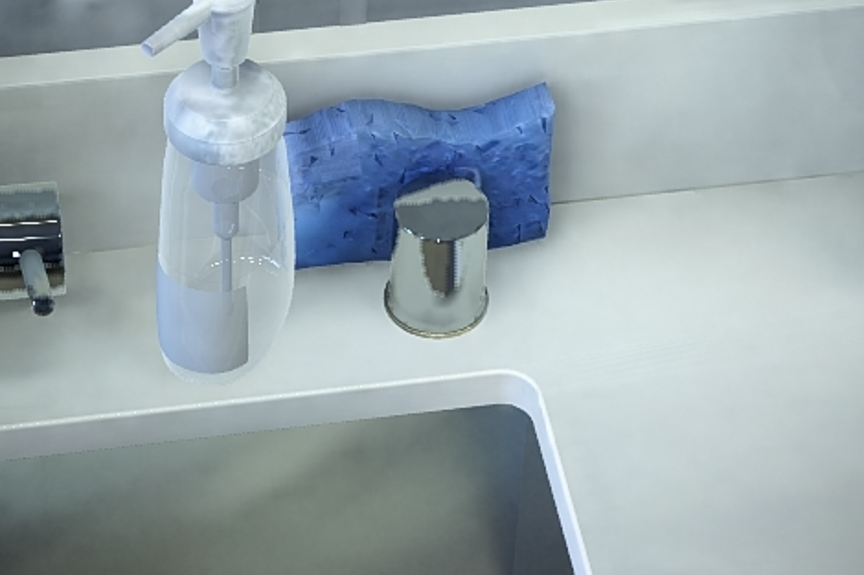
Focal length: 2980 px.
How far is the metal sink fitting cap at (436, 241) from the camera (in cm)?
126.4
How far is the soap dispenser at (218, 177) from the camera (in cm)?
120.6
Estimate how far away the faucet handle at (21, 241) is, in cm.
118.7
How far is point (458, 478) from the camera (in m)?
1.281
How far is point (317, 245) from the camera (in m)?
1.263
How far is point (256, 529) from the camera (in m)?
1.281
